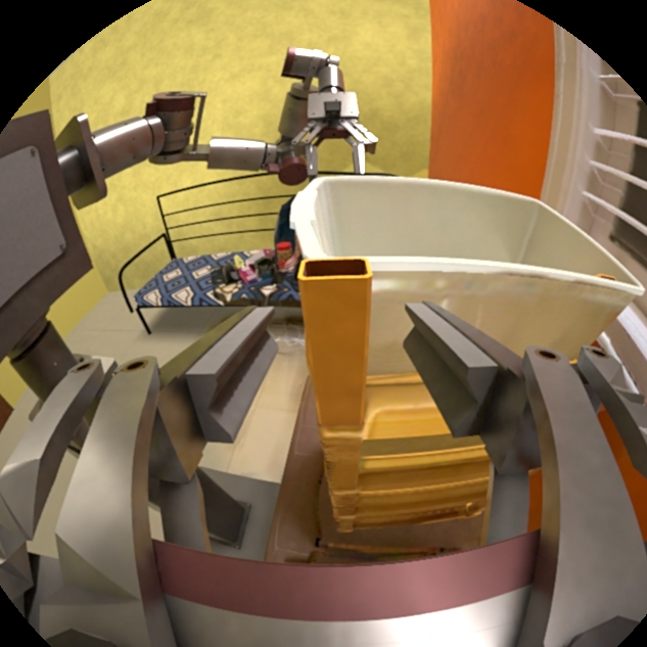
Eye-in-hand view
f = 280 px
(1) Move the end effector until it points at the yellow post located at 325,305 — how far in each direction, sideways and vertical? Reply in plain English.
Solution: Shift it 0.7 centimetres to the left and 0.5 centimetres up.
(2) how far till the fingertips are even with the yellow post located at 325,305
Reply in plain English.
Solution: 1.5 centimetres more.
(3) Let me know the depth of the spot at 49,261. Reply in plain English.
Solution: Approximately 21.3 centimetres.
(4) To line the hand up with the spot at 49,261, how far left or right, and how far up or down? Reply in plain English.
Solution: Approximately 38.3 centimetres to the left and 6.8 centimetres up.
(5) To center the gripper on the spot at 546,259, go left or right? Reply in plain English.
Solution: Should be right.
